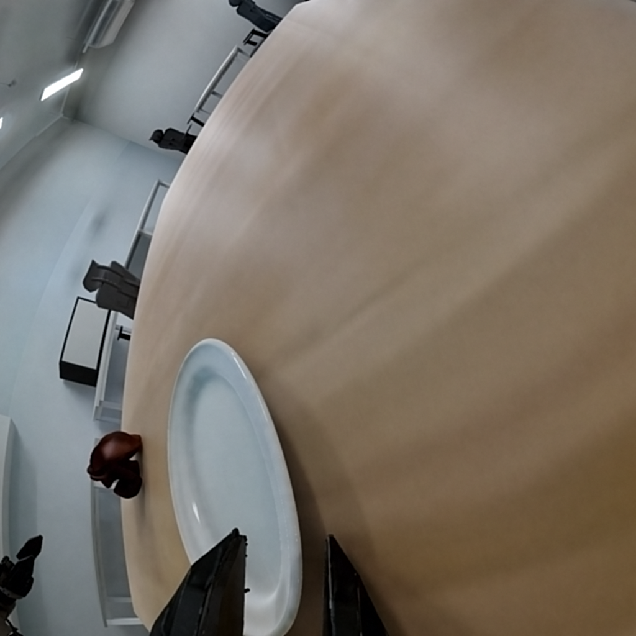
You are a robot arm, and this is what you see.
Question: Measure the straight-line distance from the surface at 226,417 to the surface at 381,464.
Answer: Approx. 99 mm.

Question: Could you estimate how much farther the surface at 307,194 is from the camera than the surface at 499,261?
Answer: Approx. 91 mm.

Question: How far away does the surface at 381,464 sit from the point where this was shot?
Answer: Approx. 88 mm.

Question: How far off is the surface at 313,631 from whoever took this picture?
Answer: Approx. 81 mm.

